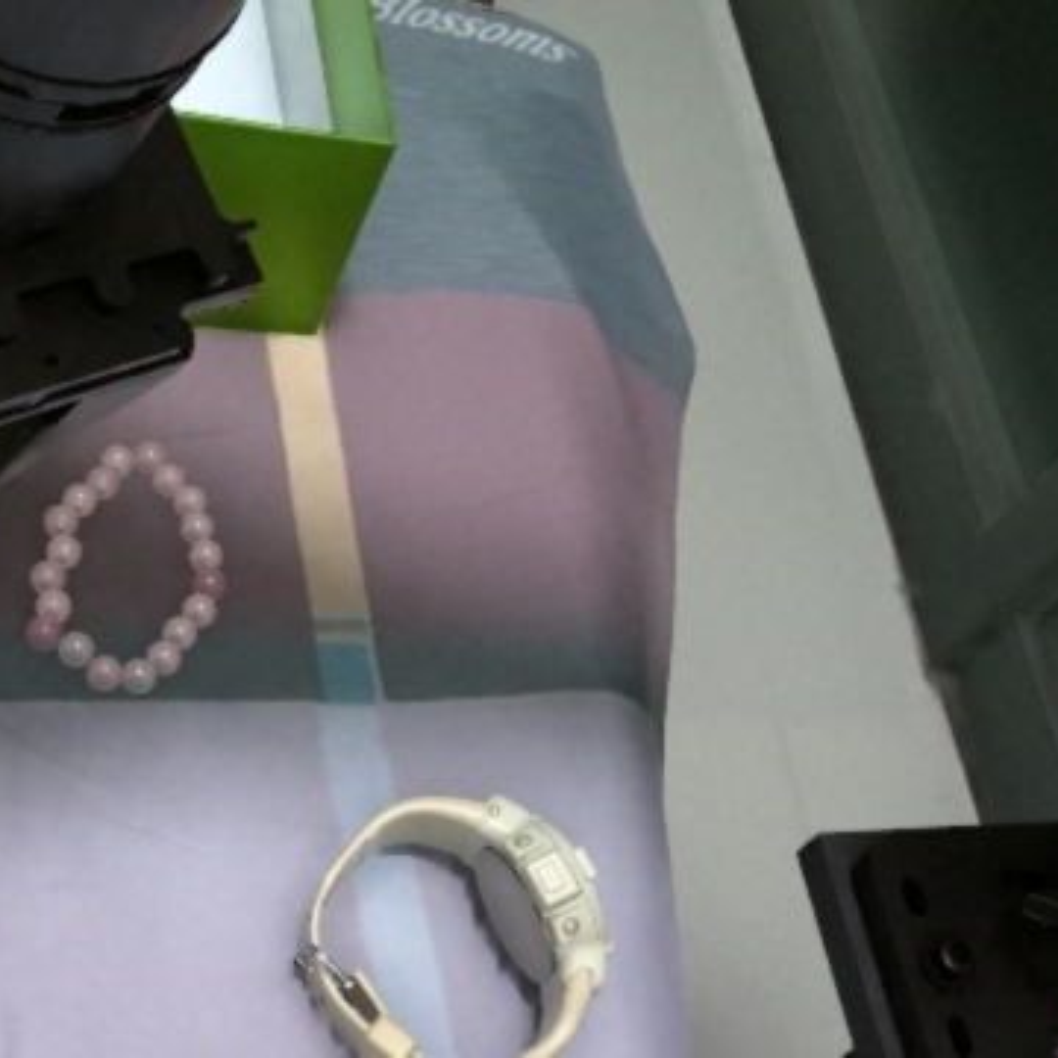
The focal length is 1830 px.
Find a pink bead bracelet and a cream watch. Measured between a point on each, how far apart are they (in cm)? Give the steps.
Pink bead bracelet: pixel (110, 459), depth ≈ 43.9 cm
Cream watch: pixel (536, 877), depth ≈ 38.7 cm
Difference in the image plane ≈ 13.7 cm
Depth difference = 43.9 - 38.7 = 5.2 cm
Distance = sqrt(difference in the image plane^2 + depth difference^2) = sqrt(13.7^2 + 5.2^2) = 14.7 cm
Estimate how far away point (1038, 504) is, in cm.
106.2
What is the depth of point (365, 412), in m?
0.484
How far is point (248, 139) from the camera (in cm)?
42.5
